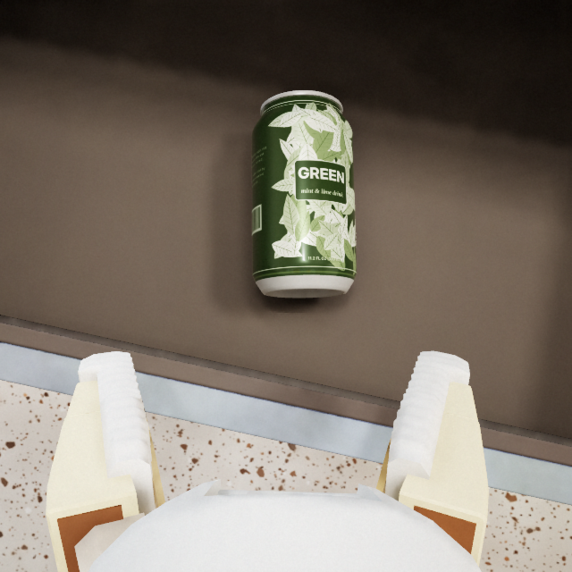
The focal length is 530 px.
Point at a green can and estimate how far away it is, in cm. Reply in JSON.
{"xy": [308, 143], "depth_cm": 31.6}
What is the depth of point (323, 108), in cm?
32.4
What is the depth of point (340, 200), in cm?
31.9
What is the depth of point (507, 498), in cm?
97.6
